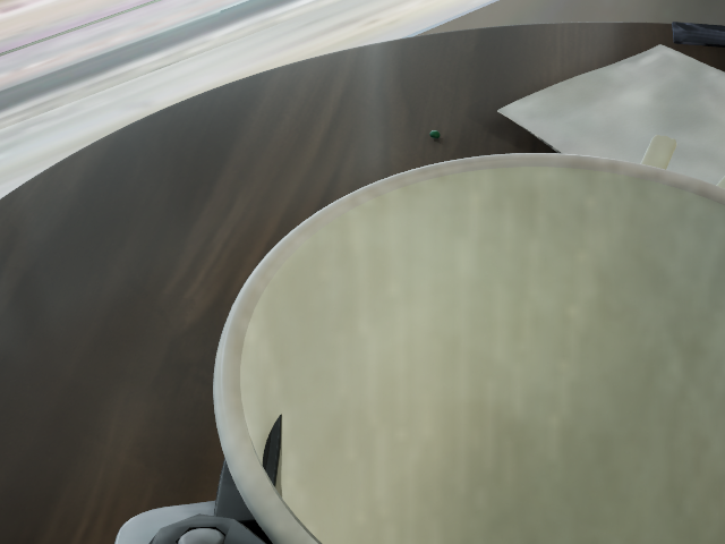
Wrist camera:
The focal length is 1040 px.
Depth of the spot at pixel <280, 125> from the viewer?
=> 566 mm
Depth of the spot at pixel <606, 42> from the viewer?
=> 636 mm
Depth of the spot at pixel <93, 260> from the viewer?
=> 478 mm
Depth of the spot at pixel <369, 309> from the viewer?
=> 165 mm
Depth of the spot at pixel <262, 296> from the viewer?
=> 139 mm
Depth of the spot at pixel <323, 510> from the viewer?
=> 174 mm
